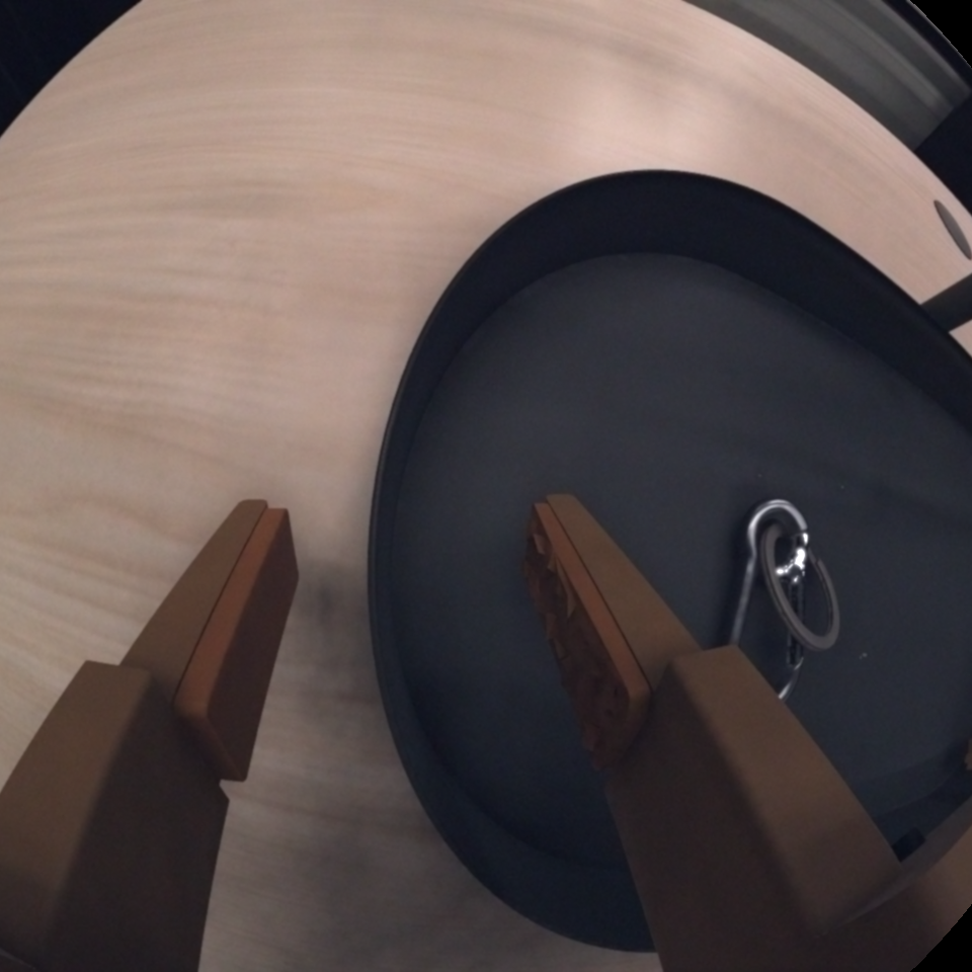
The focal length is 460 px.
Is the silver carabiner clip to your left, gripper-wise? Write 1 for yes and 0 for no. 0
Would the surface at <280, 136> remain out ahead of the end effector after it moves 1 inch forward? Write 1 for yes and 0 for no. 1
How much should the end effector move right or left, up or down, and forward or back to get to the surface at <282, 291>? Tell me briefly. Estimate: 1.0 inches left, 1.4 inches up and 1.9 inches forward.
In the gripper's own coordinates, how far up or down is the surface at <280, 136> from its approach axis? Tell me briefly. Go 3.2 inches up.
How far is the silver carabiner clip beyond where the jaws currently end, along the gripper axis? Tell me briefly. 0.3 inches or so.
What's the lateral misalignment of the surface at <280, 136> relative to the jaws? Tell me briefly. About 1.4 inches left, I think.
